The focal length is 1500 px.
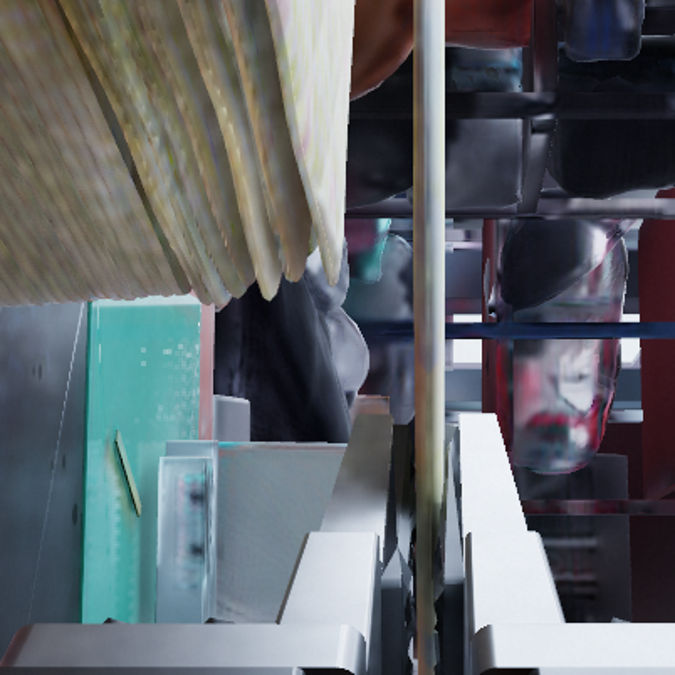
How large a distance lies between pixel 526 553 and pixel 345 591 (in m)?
0.018

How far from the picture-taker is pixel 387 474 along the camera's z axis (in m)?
0.169

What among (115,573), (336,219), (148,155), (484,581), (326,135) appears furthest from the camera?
(115,573)

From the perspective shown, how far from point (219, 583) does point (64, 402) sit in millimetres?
368

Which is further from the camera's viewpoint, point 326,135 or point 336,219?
point 336,219

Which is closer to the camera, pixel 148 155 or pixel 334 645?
pixel 334 645

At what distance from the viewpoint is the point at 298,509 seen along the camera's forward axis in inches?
38.53

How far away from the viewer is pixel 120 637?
118 mm

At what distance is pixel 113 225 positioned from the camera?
40.0 cm

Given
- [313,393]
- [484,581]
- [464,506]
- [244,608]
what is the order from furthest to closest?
[313,393] > [244,608] > [464,506] > [484,581]

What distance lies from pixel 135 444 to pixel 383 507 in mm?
616

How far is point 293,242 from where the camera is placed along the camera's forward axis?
433 millimetres

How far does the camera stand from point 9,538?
562 millimetres

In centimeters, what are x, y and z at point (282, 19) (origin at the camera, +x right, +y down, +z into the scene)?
(-1.2, -6.7, 31.2)

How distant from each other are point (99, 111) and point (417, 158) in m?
0.207

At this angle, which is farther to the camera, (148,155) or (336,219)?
(336,219)

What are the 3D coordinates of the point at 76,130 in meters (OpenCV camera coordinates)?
(-0.060, -0.048, 0.350)

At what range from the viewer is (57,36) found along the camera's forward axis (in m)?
0.310

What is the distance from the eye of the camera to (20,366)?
57.3cm

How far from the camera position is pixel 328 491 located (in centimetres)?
97.8

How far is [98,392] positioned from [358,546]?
554 millimetres

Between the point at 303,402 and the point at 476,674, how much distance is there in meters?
1.870

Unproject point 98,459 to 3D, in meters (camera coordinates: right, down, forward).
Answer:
(-0.107, 0.054, 0.688)
